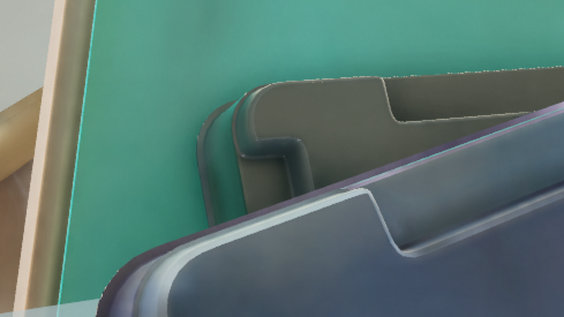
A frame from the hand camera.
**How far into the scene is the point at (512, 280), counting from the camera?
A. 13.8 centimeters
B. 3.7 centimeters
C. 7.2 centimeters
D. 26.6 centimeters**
A.

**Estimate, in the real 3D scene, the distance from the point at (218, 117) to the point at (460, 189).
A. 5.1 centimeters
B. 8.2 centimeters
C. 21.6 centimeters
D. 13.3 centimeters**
B.

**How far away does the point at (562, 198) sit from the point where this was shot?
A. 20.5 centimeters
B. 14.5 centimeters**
B.

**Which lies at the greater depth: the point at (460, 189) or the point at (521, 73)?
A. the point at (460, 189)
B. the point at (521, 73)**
B.

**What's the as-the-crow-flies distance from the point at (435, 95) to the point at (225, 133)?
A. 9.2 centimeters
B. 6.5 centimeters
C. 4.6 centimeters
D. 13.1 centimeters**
C.

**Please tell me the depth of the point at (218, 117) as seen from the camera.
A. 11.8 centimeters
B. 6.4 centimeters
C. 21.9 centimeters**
C.

